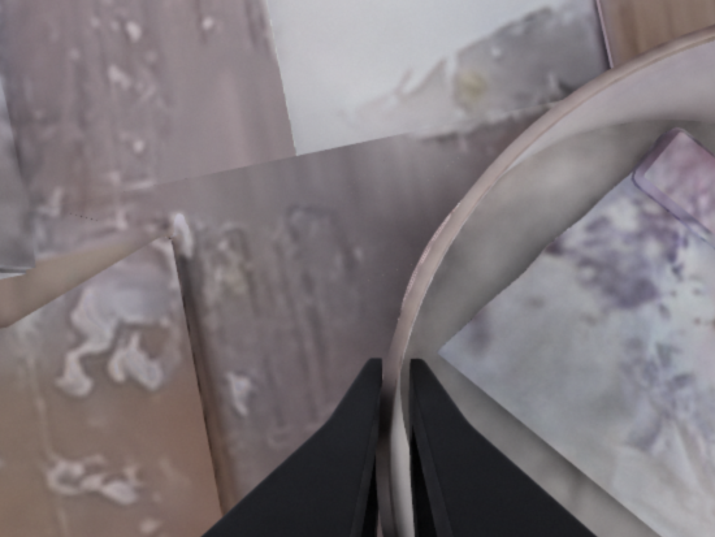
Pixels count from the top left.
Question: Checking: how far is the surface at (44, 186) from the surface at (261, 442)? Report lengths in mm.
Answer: 157

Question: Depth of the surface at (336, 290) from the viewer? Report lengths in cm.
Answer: 23

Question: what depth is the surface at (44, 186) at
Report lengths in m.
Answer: 0.24

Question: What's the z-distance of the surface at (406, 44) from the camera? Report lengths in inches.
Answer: 9

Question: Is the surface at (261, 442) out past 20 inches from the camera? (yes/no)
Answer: no

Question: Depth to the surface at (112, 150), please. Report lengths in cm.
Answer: 24

